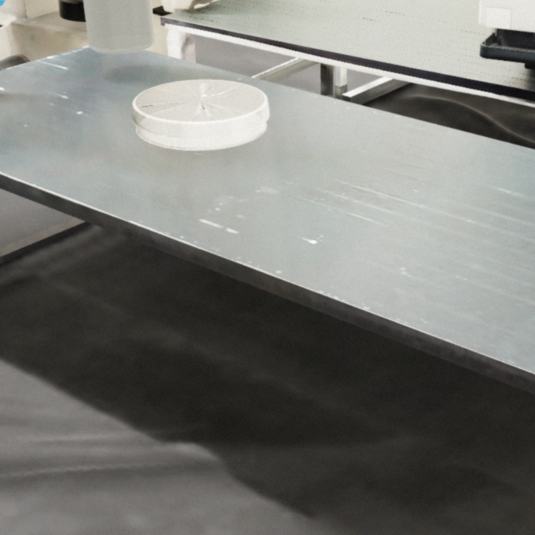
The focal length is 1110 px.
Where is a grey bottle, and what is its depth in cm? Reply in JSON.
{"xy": [126, 20], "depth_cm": 84.7}
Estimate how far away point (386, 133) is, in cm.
77.5
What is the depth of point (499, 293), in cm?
56.8
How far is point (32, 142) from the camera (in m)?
0.750
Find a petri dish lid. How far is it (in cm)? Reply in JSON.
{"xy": [228, 111], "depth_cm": 75.1}
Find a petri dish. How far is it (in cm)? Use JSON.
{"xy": [225, 144], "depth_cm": 74.4}
